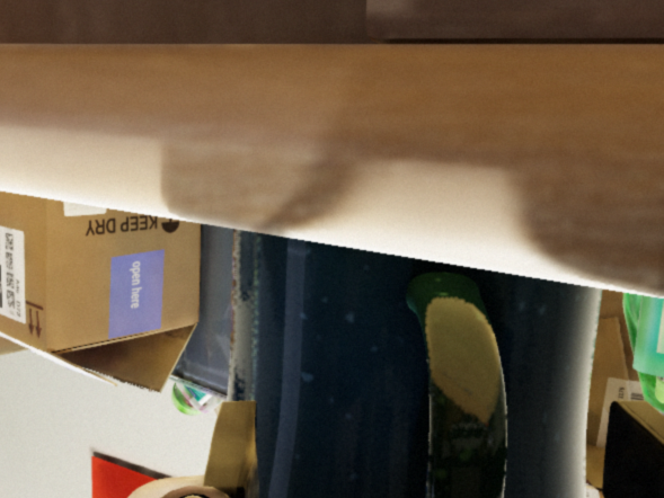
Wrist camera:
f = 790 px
Q: Along the approach direction, how far is the spot at (521, 405) past the fingertips? A rough figure will do.
A: roughly 1 cm
Q: Along the approach vector, what's the offset from the TCP to the spot at (288, 379)? A rough figure will do.
A: roughly 2 cm
Q: In the left-right direction, how far is the spot at (505, 363) from the fingers? A rough figure will do.
A: 2 cm right
